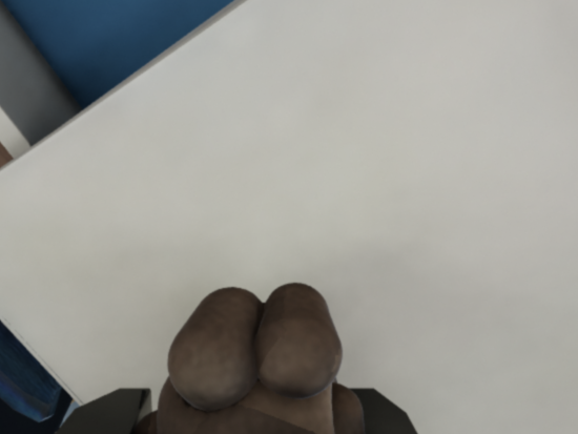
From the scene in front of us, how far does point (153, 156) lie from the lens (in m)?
0.14

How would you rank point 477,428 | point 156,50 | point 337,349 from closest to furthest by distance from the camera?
point 337,349
point 477,428
point 156,50

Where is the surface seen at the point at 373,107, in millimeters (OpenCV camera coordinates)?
(17, -22, 140)

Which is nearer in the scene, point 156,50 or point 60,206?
point 60,206

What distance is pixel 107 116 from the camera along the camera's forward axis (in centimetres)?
14.0

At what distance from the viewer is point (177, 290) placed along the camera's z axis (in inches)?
6.05

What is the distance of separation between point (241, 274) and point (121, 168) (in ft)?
0.11

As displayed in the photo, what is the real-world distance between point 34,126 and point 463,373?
0.12m

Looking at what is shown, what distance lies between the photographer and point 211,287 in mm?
154

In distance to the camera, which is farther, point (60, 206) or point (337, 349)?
point (60, 206)

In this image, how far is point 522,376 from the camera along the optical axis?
163mm

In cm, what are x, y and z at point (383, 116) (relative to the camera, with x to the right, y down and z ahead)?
(1.9, -2.1, 14.1)

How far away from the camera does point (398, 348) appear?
0.16m

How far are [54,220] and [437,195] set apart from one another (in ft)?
0.27

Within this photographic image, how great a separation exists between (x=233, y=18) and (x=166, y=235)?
0.05m

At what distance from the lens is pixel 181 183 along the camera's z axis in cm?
14.5

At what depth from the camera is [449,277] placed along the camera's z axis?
0.15m

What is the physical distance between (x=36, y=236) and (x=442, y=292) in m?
0.09

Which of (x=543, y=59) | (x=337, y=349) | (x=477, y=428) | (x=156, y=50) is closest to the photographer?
(x=337, y=349)

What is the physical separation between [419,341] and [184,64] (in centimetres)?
8.1

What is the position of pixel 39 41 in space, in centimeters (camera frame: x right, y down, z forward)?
(-6.8, -4.8, 18.8)

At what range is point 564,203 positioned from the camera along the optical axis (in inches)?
5.83

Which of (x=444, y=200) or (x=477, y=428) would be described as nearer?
(x=444, y=200)
